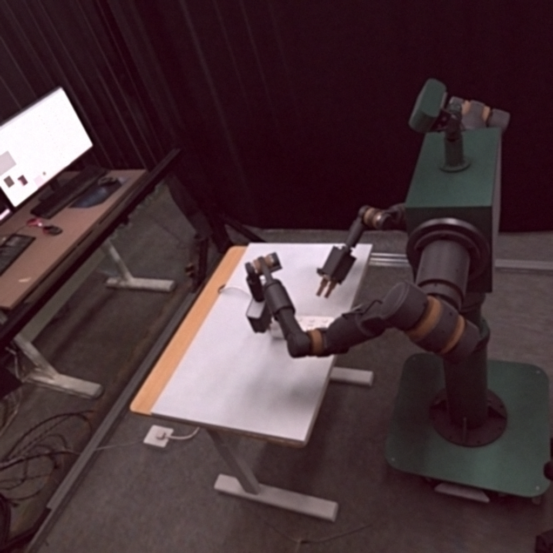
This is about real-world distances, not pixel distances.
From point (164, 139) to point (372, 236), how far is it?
1.36m

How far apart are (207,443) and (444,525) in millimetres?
1027

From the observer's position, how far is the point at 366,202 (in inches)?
112.26

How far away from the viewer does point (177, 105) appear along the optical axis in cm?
294.5

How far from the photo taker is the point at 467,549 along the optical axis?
1.65 meters

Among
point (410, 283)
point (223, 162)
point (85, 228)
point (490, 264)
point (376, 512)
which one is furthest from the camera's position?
point (223, 162)

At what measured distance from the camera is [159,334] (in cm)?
286.8

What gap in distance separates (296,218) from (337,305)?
61.70 inches

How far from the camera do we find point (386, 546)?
1.72 m

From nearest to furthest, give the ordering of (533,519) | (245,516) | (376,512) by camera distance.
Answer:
1. (533,519)
2. (376,512)
3. (245,516)

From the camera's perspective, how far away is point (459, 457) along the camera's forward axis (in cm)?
163.3

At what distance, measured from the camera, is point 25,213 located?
2648 mm

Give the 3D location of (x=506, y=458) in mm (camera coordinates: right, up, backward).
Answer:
(728, -575, -1590)

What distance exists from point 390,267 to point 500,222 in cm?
60.8

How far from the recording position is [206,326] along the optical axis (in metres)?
1.74

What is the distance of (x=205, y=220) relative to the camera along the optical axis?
2.94 m

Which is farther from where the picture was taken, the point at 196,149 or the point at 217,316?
the point at 196,149

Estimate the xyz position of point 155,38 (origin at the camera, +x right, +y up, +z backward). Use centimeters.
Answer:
(-64.6, 127.0, -268.0)

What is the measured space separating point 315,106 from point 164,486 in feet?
6.33

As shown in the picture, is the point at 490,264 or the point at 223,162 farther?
the point at 223,162

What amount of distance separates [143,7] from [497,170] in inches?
86.92

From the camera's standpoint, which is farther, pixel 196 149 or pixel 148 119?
pixel 196 149

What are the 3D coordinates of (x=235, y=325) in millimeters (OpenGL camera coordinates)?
(-140, -166, -1704)
